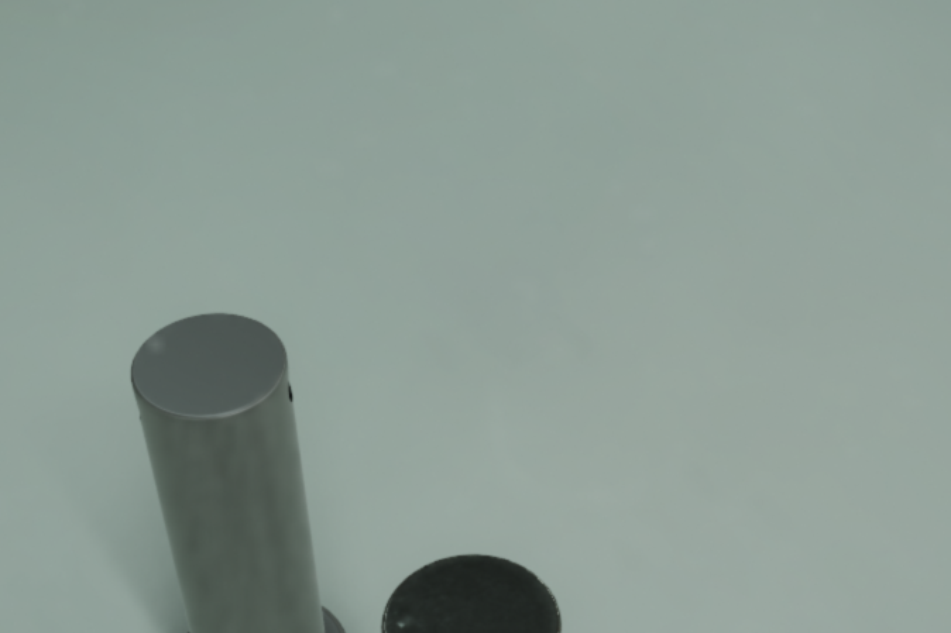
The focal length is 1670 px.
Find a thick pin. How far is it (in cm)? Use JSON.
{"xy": [227, 412], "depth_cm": 20.4}
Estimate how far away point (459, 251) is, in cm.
32.7
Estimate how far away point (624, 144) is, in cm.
35.1
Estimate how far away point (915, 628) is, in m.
0.26
